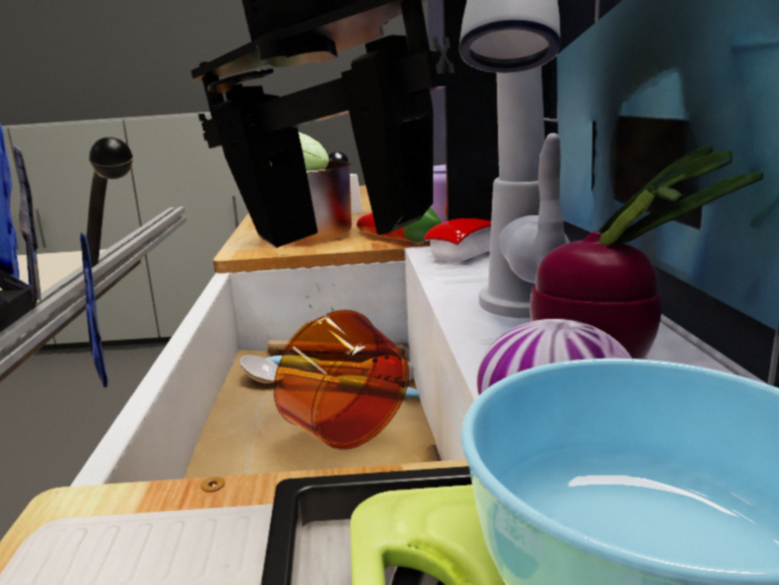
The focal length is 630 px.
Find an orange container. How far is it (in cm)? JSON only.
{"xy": [346, 401], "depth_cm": 37.8}
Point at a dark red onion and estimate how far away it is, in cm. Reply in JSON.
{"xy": [608, 288], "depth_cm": 25.1}
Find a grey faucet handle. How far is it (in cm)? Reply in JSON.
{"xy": [518, 251], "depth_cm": 33.0}
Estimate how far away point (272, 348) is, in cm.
55.6
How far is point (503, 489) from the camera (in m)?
0.111
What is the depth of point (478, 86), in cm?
50.8
